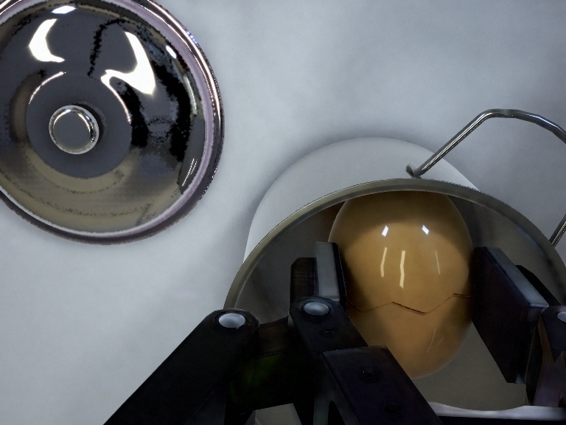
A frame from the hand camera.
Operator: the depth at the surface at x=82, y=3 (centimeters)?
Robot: 17.9 centimeters.
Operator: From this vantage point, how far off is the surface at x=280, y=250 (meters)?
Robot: 0.214 meters.
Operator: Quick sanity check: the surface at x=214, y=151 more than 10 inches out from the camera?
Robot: No.
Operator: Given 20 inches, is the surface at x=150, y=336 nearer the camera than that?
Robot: Yes.
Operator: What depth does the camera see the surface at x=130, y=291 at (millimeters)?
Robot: 222 millimeters.
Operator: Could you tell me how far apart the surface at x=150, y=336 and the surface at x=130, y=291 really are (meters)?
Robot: 0.022 meters.
